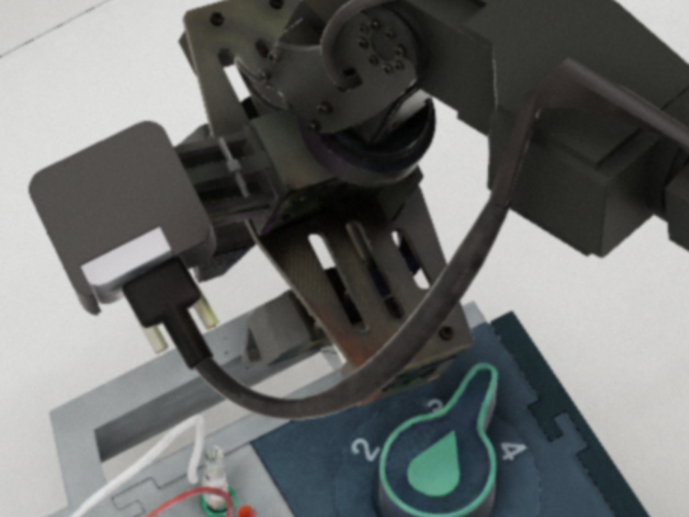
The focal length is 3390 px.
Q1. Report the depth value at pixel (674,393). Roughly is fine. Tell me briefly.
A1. Around 133 cm.

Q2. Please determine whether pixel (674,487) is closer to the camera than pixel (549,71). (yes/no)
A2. no

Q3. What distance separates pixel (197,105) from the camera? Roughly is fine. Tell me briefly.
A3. Pixel (197,105) sits about 140 cm away.

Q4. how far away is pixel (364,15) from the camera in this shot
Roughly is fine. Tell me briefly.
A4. The camera is 105 cm from pixel (364,15).

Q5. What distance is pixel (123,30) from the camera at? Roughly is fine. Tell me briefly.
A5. It's 142 cm away.

